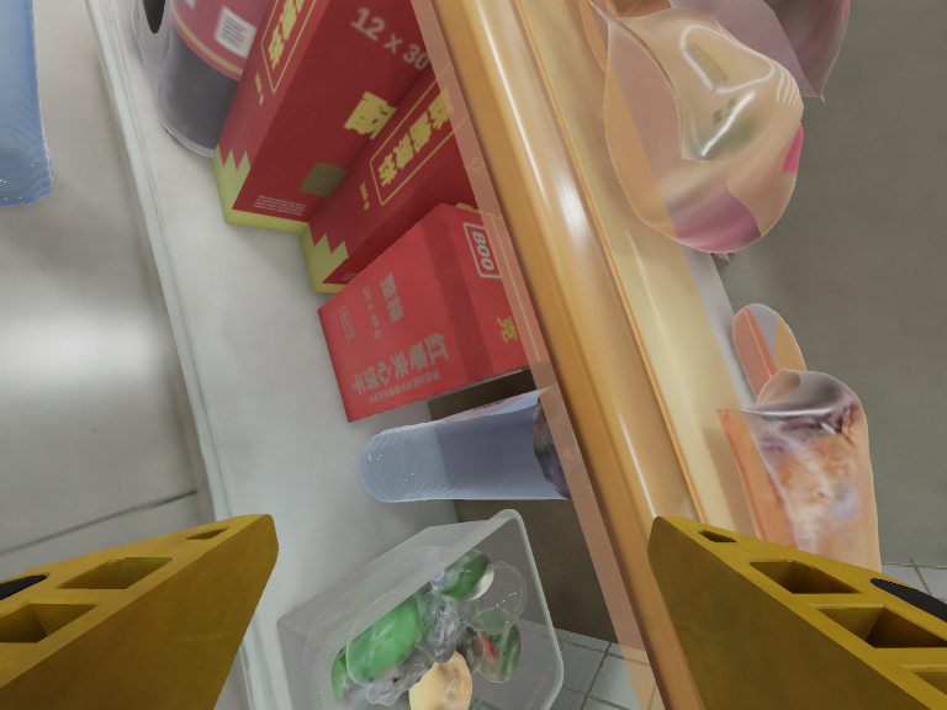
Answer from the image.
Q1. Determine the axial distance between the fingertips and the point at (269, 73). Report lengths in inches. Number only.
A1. 9.2

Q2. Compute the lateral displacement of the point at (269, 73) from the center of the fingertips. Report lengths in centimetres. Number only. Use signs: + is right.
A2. -14.0

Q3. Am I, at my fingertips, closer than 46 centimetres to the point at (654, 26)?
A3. Yes.

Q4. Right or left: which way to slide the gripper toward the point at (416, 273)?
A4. left

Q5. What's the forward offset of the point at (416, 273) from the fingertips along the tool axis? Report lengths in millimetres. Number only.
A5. 214

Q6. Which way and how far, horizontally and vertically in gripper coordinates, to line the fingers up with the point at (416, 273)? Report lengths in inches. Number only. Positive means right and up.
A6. -1.6, 1.6

